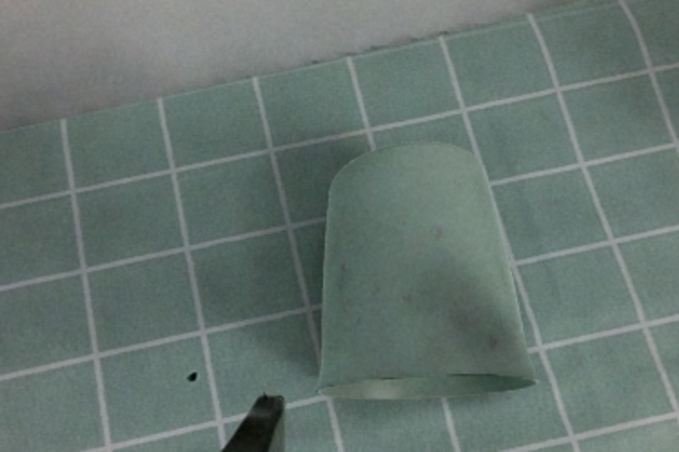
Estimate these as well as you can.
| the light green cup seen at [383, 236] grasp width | 2.5 in |
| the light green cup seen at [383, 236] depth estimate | 6.2 in |
